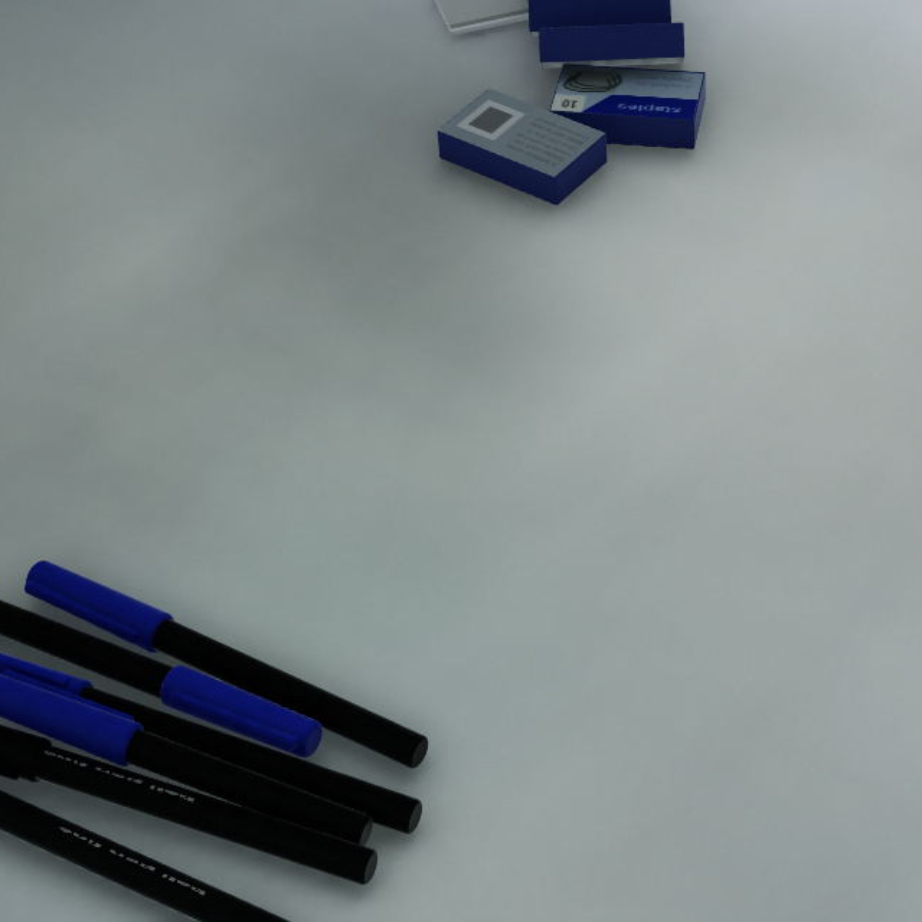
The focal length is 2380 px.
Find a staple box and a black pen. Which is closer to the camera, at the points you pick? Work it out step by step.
Staple box: at (594, 45), depth ~ 83.0 cm
Black pen: at (226, 823), depth ~ 60.6 cm
Depths: 60.6 < 83.0
Closer: black pen
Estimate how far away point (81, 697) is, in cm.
63.3
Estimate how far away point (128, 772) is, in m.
0.619
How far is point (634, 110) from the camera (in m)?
0.818
